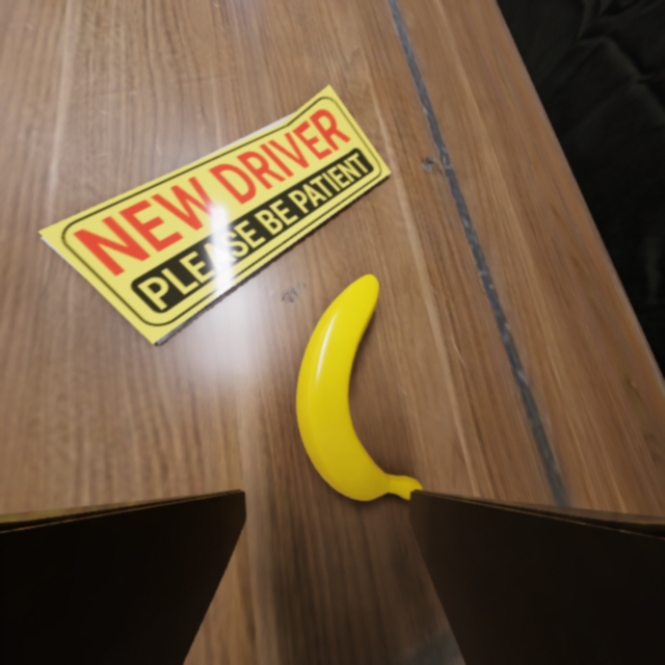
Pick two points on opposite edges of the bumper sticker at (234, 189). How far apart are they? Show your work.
Actual size ≈ 26.8 cm
Opposite edges: (95, 287), (347, 110)
Size in the image = sqrt((347 - 95)^2 + (287 - 110)^2) = 308 px
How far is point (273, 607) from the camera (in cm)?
12.1
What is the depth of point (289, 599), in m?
0.124
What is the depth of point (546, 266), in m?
0.258
